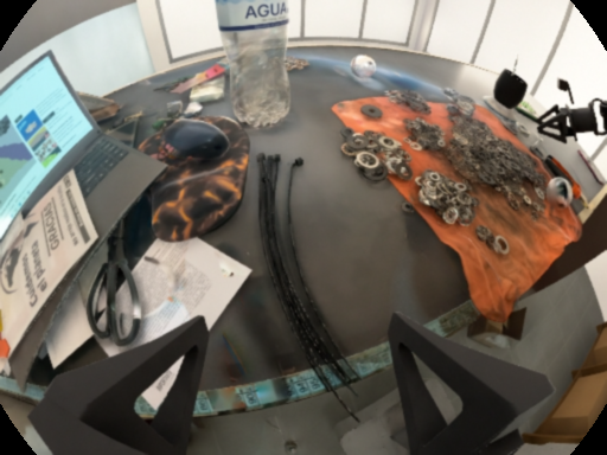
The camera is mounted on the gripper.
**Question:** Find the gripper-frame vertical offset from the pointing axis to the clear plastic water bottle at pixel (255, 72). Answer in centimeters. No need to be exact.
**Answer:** up: 16 cm

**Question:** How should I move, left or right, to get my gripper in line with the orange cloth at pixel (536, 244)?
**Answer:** right

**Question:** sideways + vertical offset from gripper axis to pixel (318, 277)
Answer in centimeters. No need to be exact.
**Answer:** right: 2 cm; down: 3 cm

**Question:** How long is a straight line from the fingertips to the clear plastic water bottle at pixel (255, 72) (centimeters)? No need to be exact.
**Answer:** about 27 cm

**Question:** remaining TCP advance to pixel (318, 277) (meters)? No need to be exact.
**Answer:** about 0.09 m

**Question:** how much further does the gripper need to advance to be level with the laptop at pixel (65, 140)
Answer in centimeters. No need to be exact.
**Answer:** about 18 cm

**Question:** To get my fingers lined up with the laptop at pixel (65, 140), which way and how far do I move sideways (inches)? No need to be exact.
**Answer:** left: 14 in

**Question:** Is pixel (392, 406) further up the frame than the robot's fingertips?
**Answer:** no

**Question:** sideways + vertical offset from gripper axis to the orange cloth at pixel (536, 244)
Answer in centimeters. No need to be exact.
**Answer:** right: 32 cm; down: 2 cm

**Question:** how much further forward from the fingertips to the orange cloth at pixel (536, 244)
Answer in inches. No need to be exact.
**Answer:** about 4 in

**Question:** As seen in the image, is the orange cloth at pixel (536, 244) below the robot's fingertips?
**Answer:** no

